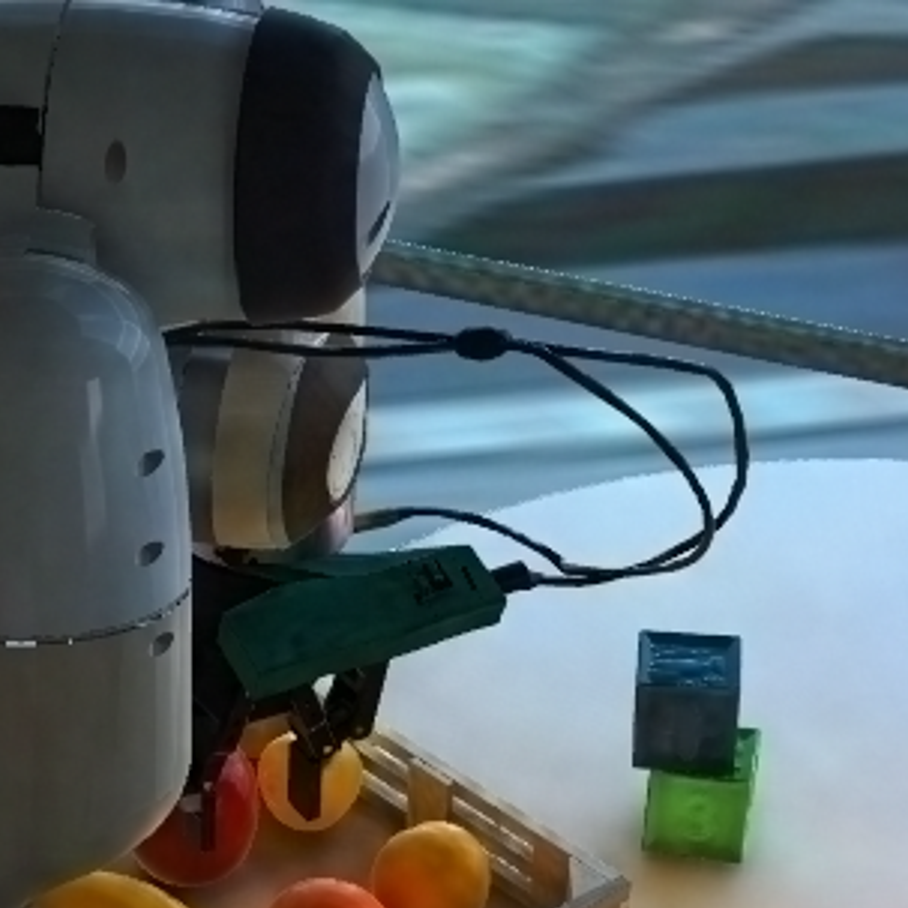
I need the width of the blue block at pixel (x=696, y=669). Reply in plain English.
The width of the blue block at pixel (x=696, y=669) is 0.05 m.
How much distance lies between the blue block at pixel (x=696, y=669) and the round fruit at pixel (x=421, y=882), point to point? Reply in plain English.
The Euclidean distance from the blue block at pixel (x=696, y=669) to the round fruit at pixel (x=421, y=882) measures 0.20 m.
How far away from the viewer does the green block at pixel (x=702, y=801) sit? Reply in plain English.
The camera sees the green block at pixel (x=702, y=801) at a depth of 2.04 m.
